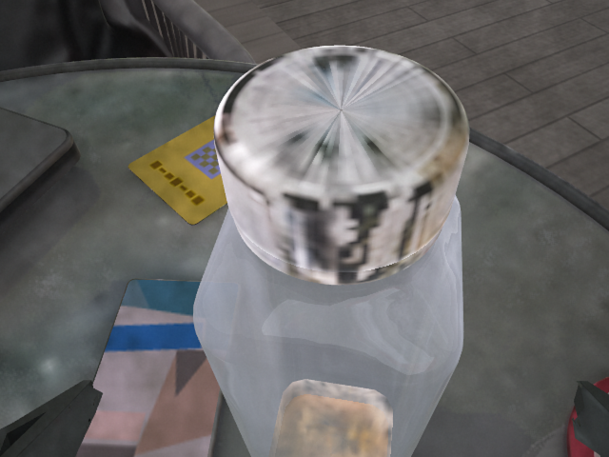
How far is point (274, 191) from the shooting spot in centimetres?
6.0

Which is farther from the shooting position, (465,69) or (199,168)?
(465,69)

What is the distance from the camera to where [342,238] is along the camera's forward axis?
6.2 cm

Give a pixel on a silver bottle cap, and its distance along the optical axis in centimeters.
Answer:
(324, 220), 6.0 centimeters

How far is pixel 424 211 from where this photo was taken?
2.48 inches

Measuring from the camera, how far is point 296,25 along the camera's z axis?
6.214 feet

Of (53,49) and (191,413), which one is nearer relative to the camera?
(191,413)

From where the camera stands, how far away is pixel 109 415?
0.227 meters

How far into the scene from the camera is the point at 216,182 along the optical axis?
32.8 centimetres

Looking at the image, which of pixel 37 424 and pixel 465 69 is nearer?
pixel 37 424

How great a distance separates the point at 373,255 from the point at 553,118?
1683 millimetres

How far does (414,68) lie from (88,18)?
56.3 cm

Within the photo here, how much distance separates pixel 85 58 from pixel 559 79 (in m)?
1.616

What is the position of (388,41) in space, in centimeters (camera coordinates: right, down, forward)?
(31.8, -70.6, 181.5)

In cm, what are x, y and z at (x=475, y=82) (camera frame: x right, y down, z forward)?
(58.8, -50.3, 164.1)

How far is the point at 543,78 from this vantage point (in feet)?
5.426

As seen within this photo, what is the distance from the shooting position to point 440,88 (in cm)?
7.2
